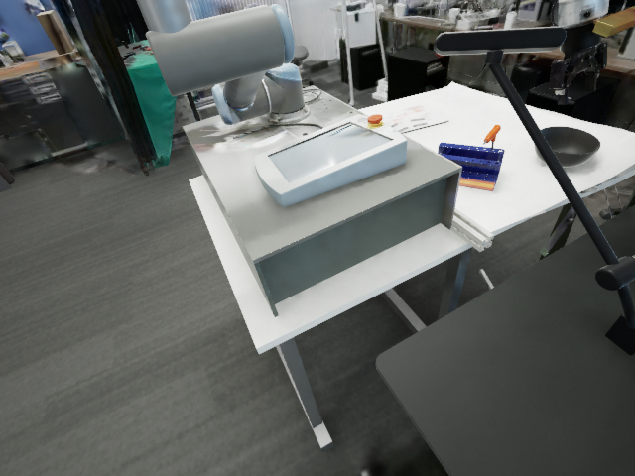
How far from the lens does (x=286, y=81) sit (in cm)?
99.8

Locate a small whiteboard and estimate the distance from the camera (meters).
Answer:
[415,111], 1.442 meters

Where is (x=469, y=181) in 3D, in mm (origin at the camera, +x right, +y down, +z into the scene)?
(461, -170, 1009)

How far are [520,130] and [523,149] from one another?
135 mm

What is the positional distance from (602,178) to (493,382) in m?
0.727

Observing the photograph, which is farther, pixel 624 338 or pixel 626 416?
pixel 624 338

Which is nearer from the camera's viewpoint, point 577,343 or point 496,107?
point 577,343

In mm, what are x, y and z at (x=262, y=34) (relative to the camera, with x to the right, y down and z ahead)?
(-96, -356, 582)

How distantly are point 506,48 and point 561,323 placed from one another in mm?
547

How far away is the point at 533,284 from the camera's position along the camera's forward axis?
76.4cm

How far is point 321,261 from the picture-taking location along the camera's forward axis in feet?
2.560

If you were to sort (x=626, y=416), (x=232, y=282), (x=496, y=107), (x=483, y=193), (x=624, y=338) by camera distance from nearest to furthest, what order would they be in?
1. (x=626, y=416)
2. (x=624, y=338)
3. (x=232, y=282)
4. (x=483, y=193)
5. (x=496, y=107)

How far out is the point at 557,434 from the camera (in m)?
0.552

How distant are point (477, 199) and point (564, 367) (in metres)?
0.500

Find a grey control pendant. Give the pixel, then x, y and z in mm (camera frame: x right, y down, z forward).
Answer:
(329,165), at (29, -169, 774)

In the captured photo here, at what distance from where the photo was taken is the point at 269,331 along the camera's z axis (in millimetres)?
749

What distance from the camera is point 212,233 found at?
1031mm

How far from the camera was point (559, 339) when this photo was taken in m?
0.665

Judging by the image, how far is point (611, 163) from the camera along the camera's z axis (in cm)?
98.3
